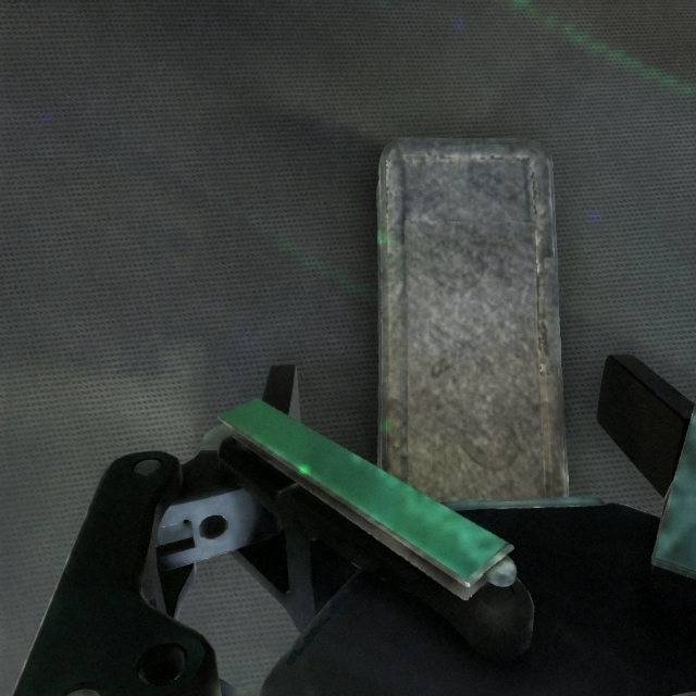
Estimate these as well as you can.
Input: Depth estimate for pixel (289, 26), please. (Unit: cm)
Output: 20.4 centimeters
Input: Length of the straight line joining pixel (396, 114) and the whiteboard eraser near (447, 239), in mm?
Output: 65 millimeters
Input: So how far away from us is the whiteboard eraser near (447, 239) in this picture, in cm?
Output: 16.4 centimeters
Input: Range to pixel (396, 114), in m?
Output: 0.203 meters
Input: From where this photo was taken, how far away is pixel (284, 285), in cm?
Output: 19.0 centimeters
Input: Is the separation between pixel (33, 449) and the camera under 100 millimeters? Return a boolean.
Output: false
